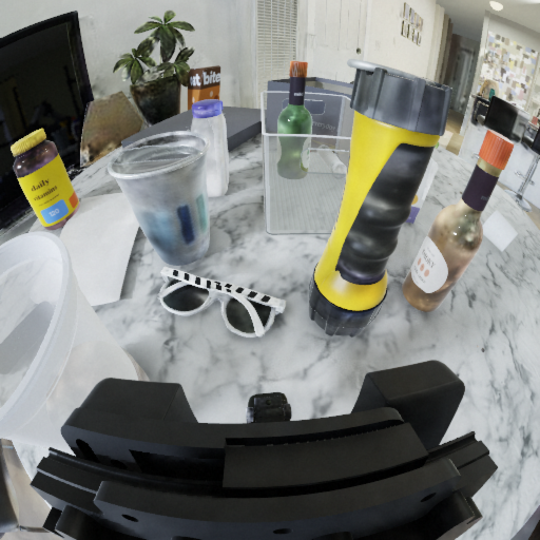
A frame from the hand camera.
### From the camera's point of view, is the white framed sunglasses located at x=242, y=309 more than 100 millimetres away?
yes

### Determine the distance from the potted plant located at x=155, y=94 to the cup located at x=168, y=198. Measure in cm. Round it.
71

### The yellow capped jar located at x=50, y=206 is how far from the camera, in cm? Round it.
30

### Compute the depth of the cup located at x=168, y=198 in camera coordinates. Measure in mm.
204

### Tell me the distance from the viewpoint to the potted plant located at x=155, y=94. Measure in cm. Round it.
64

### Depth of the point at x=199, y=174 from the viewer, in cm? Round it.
21

